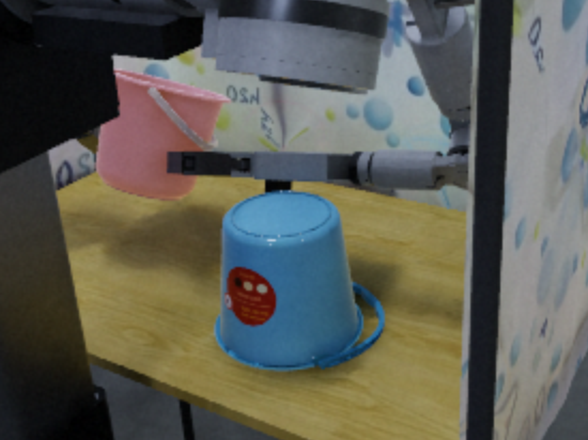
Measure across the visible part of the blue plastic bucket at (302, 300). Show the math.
Physical size ≈ 23.1 cm
Edge pixels: (299, 192), (299, 369)
Size in pixels = 369 − 192 = 177 px
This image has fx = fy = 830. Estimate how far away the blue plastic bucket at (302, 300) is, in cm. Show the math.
Distance from the camera = focal length × physical size / size in pixels = 830 × 23.1 / 177 = 108.3 cm
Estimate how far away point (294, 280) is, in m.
1.011
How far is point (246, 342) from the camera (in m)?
1.052
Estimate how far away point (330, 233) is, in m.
1.024
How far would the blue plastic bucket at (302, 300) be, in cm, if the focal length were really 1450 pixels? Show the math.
Distance from the camera = focal length × physical size / size in pixels = 1450 × 23.1 / 177 = 189.2 cm
